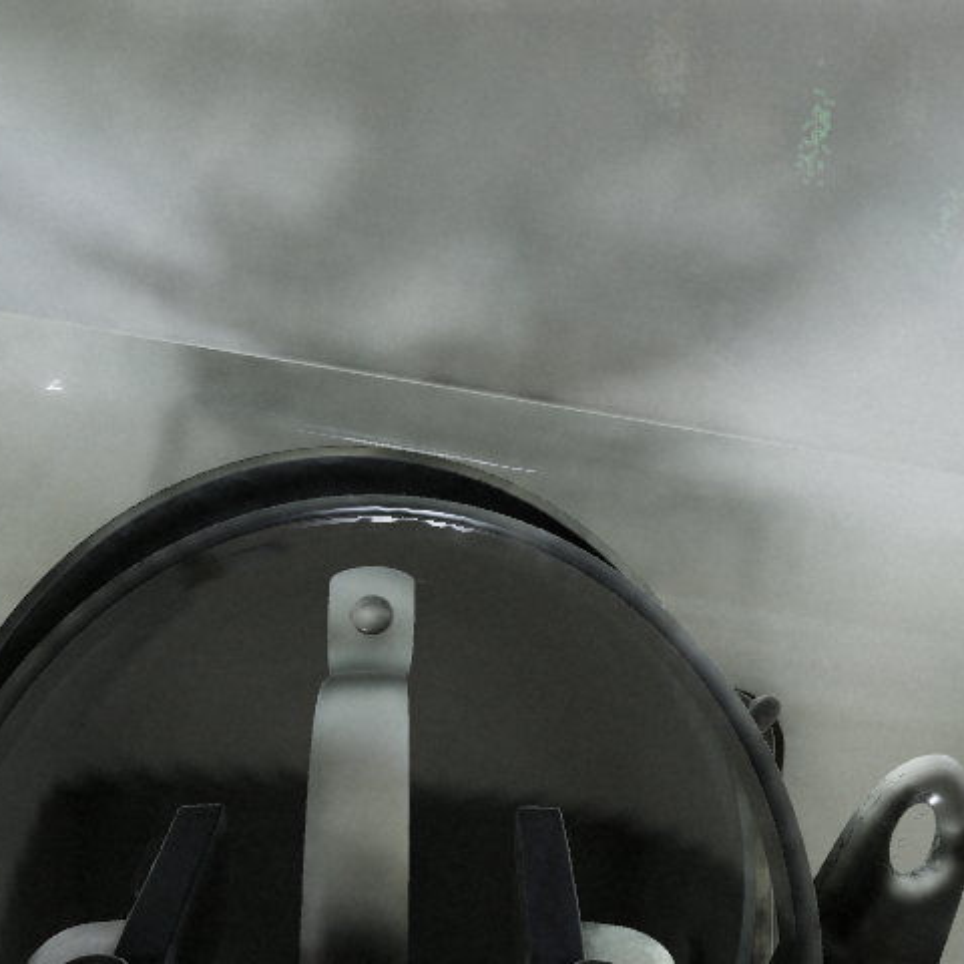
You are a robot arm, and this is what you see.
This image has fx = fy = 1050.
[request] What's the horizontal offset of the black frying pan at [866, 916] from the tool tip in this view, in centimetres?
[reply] right 10.0 centimetres
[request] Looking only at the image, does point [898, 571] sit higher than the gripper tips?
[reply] yes
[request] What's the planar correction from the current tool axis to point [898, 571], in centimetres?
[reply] right 16.4 centimetres and down 2.0 centimetres
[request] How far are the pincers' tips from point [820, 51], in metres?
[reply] 0.143 metres
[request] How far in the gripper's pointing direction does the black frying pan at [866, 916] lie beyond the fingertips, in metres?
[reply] 0.033 metres
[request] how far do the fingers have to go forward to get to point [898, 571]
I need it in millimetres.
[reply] 180 millimetres
